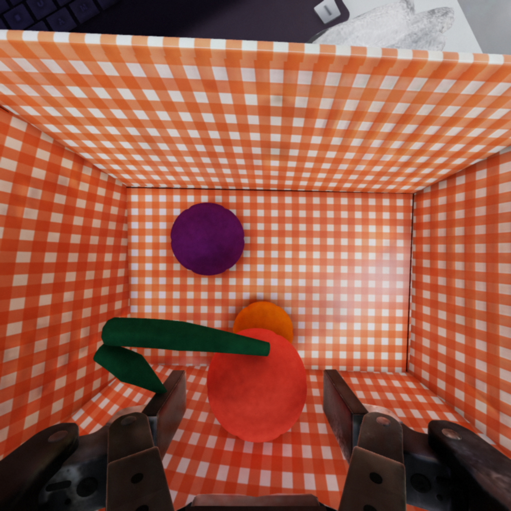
### How far is the plush plum at pixel (207, 239) displaced vertically from the end effector's aim, in the end effector frame in inches? Digits only. Use signs: + is up.
3.2

### Side of the plush plum at pixel (207, 239) with respect to the end effector: left or right?
left

### How much further along its pointing direction must the tool tip go to reach the level of the plush plum at pixel (207, 239) in inches? Digits only.
0.3

